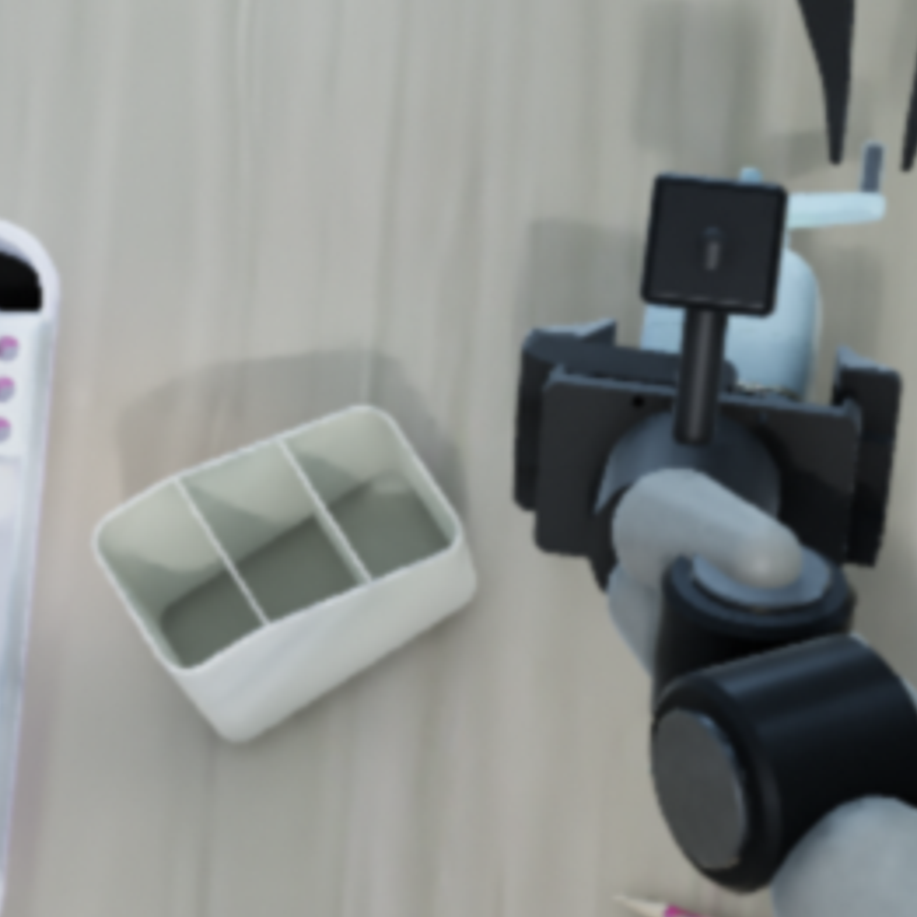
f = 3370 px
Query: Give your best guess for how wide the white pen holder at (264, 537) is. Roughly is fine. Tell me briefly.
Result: That'd be about 0.1 m.
